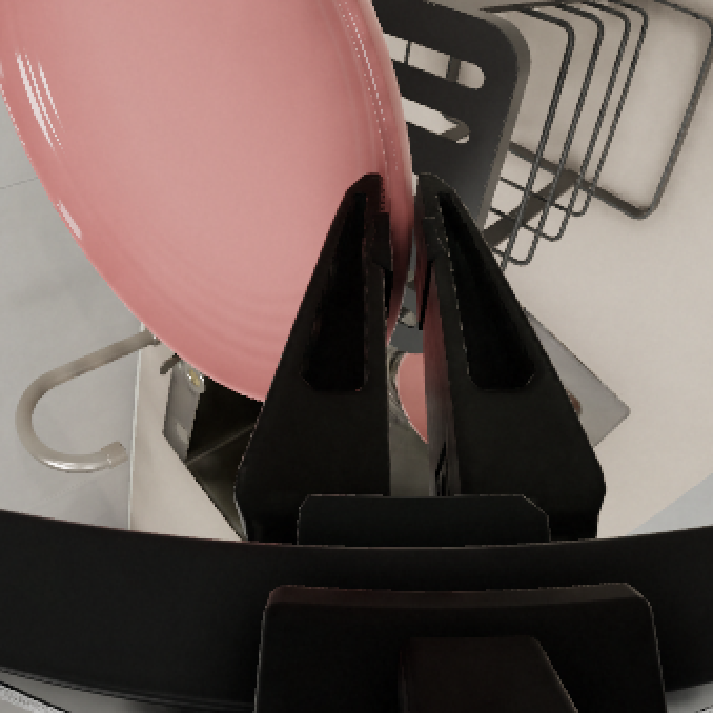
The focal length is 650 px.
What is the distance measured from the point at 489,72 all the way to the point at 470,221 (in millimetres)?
78

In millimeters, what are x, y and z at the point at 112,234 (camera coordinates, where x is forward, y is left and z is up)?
(214, 85, 41)

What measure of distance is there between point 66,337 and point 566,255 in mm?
690

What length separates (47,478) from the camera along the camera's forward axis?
110.4 cm

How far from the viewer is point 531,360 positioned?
0.081 m

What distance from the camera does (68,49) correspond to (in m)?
0.177

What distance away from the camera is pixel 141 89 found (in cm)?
16.3

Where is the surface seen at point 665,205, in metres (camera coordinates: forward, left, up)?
(0.330, -0.174, 0.078)

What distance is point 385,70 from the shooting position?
86 mm

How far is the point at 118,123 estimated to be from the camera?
7.21 inches

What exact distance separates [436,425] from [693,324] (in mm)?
321

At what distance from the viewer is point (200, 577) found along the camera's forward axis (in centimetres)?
4.9

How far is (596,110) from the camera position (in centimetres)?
33.4

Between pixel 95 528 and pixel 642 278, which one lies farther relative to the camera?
pixel 642 278

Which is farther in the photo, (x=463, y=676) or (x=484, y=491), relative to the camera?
(x=484, y=491)

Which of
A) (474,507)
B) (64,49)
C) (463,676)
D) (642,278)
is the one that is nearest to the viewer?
(463,676)

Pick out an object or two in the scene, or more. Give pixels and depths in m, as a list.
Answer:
- pink plate (226, 64): 0.133 m
- faucet (70, 371): 0.674 m
- dark grey rack (482, 112): 0.165 m

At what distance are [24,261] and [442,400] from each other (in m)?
0.712
